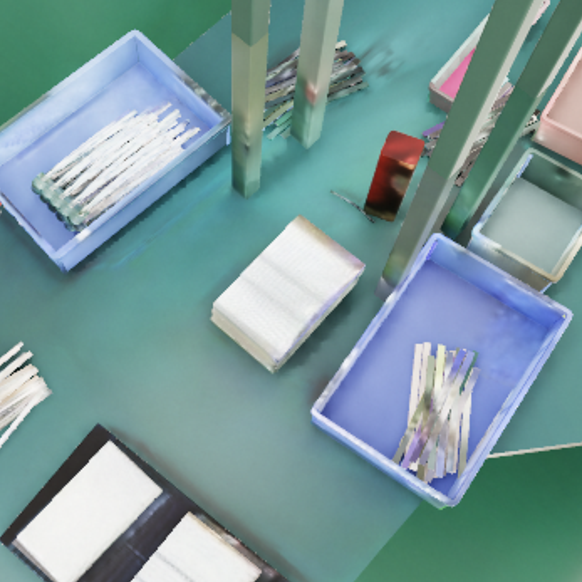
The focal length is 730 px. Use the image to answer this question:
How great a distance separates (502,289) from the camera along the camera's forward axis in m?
1.41

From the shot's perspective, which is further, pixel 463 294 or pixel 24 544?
pixel 463 294

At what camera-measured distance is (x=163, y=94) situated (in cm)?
159.0

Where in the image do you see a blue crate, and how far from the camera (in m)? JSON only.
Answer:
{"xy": [473, 316], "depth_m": 1.420}

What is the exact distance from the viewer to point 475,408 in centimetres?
134.0

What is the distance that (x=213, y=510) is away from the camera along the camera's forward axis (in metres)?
1.22

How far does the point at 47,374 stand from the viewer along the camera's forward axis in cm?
131.0

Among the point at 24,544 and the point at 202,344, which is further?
the point at 202,344

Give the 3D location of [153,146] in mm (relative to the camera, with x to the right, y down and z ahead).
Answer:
(-276, -278, 1499)

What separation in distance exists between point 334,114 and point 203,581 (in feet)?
3.21

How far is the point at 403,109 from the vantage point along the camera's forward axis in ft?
5.31

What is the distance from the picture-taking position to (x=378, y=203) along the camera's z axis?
1.46 meters

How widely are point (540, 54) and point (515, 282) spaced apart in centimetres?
42.5

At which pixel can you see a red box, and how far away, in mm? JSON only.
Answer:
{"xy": [403, 155], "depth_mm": 1343}

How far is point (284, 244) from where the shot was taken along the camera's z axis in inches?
53.56

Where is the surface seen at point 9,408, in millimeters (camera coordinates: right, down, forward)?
(-510, 211, 1270)

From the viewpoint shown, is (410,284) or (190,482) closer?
(190,482)

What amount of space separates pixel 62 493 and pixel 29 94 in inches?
67.63

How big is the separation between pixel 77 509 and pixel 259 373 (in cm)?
40.6
